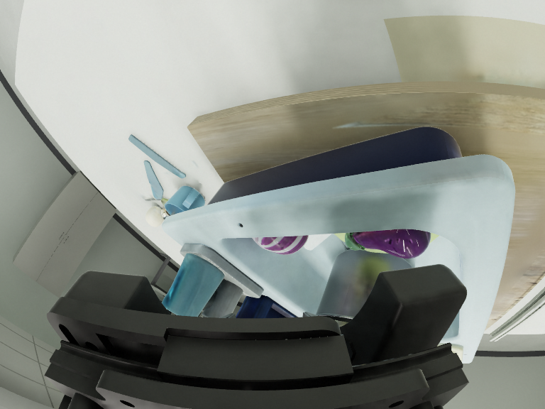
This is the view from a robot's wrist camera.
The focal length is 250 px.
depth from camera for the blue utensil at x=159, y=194 44.1 cm.
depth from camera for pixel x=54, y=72 26.9 cm.
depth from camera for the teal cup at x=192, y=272 20.4 cm.
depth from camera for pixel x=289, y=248 18.6 cm.
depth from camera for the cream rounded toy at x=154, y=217 48.1 cm.
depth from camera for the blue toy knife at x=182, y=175 34.5 cm.
